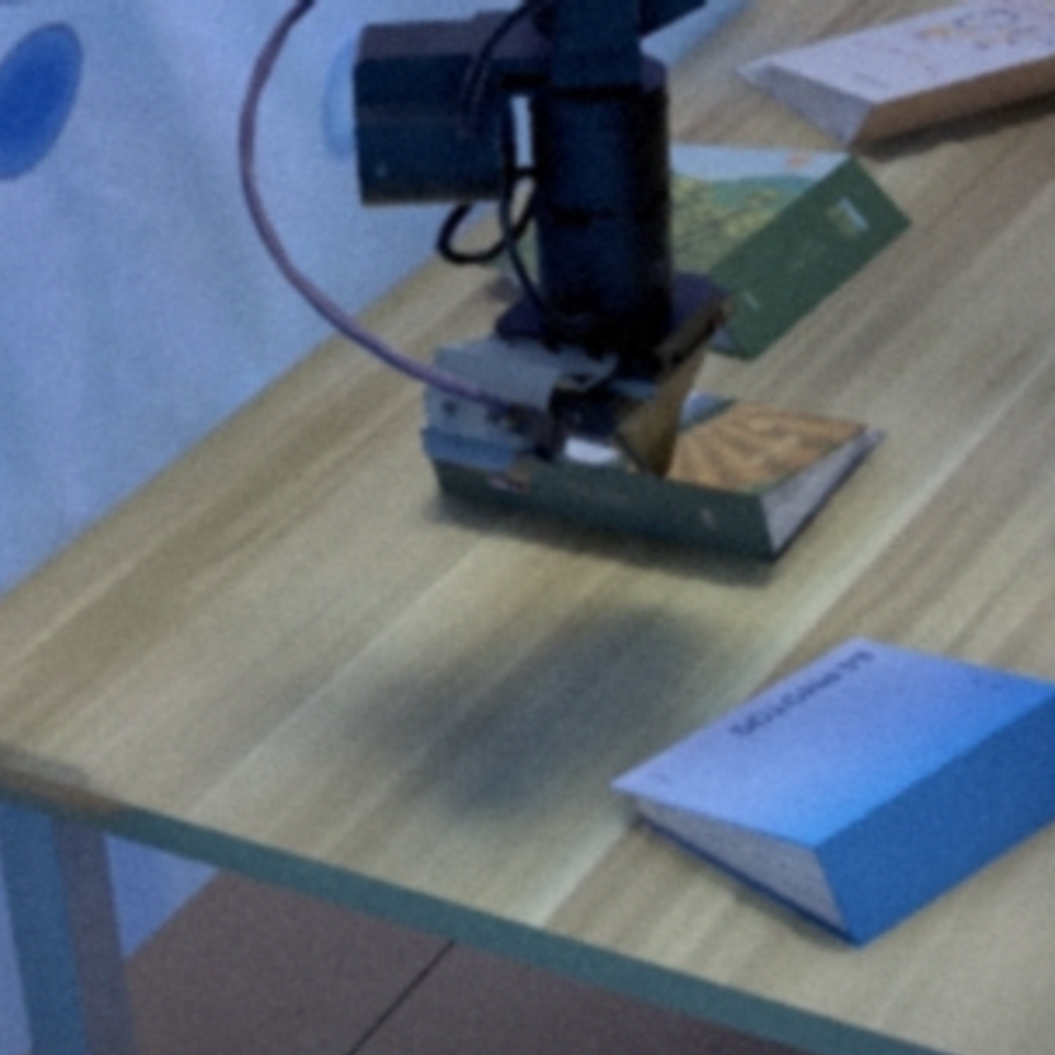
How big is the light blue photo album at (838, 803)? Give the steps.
Actual size ≈ 15.8 cm
Opposite edges: (725, 871), (1044, 680)
Size in pixels = √((1044 − 725)² + (871 − 680)²) = 372 px
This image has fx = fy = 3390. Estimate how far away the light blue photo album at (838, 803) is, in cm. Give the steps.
Depth = focal length × actual size / size in pixels = 3390 × 15.8 / 372 = 144.0 cm
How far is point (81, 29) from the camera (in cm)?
152.1
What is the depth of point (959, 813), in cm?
134.7
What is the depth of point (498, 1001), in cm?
247.8
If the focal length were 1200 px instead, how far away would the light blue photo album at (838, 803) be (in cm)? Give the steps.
Depth = focal length × actual size / size in pixels = 1200 × 15.8 / 372 = 51.0 cm
